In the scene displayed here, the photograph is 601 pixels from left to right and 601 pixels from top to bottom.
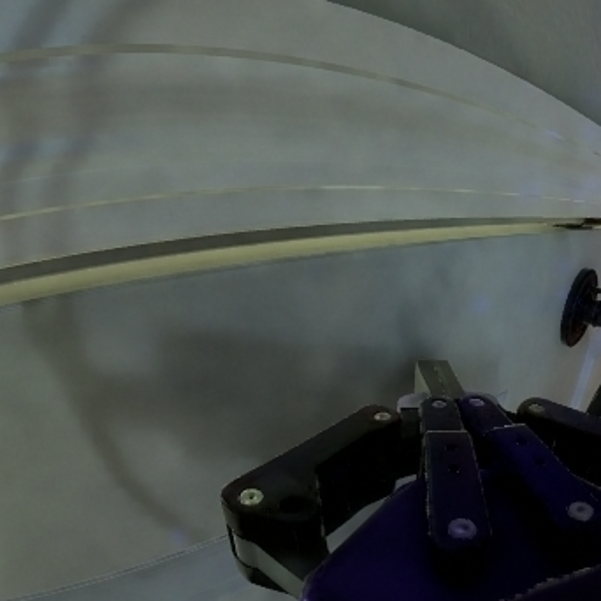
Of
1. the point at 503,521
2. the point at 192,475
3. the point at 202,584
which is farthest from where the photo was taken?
the point at 202,584

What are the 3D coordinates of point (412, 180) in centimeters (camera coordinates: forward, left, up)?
(12.4, -3.6, 3.9)

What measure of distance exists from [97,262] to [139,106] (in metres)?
0.039

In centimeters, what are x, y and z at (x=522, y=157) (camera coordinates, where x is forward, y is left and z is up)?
(15.8, -10.1, 6.7)

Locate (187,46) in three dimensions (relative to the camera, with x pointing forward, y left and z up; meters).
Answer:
(0.073, 0.025, 0.054)

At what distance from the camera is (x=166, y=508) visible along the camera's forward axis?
0.118m

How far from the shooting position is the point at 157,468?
0.369 feet

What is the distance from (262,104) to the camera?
9.1 centimetres

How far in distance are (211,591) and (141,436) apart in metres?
0.099

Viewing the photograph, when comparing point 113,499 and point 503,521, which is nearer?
point 503,521

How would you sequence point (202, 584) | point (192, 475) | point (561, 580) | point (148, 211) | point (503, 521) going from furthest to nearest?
point (202, 584) > point (192, 475) > point (148, 211) > point (503, 521) > point (561, 580)

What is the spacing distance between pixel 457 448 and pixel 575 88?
0.239 metres

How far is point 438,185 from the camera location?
5.16 inches

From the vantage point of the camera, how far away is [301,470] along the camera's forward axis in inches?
3.50

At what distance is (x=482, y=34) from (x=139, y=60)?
142 mm

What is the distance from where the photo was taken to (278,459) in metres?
0.094

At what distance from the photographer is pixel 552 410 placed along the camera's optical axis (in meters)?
0.103

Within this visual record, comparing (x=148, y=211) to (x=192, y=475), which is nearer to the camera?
(x=148, y=211)

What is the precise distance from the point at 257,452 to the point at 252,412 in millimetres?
17

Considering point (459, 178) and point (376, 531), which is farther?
point (459, 178)

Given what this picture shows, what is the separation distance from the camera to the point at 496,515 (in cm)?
6.9

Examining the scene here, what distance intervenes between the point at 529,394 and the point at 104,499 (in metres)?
0.275

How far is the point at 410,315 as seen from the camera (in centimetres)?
15.4
